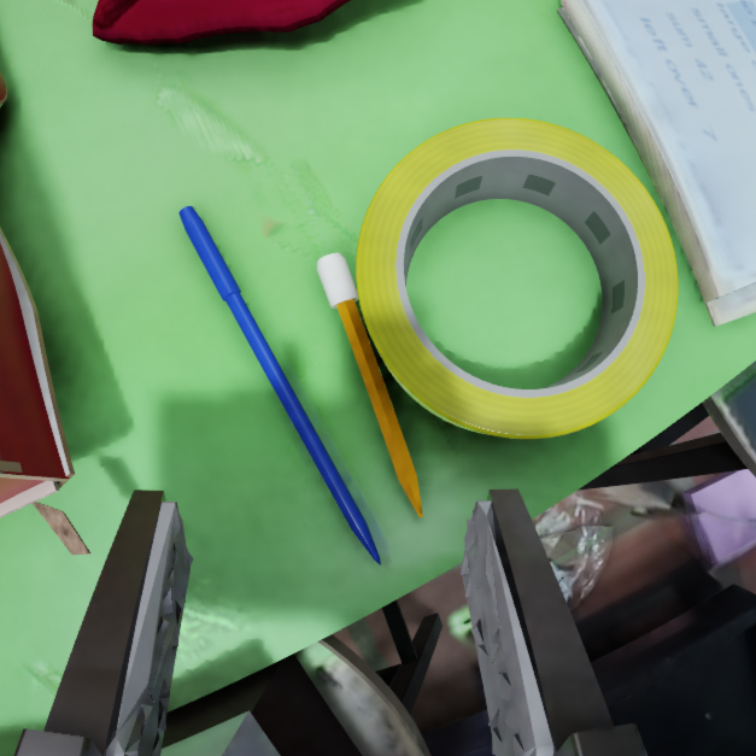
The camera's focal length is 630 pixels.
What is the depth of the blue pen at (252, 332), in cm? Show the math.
True span ≈ 16.1 cm
Opposite edges: (184, 207), (377, 562)
Span in the image = √((377 - 184)² + (562 - 207)²) = 404 px
Distance = focal length · true span / span in the image = 630 · 16.1 / 404 = 25.1 cm
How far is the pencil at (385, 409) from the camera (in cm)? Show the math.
True span ≈ 10.1 cm
Opposite edges: (327, 254), (421, 506)
Span in the image = √((421 - 327)² + (506 - 254)²) = 269 px
Distance = focal length · true span / span in the image = 630 · 10.1 / 269 = 23.7 cm
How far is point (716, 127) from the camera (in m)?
0.200
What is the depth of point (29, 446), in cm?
17.8
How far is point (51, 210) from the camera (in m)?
0.265
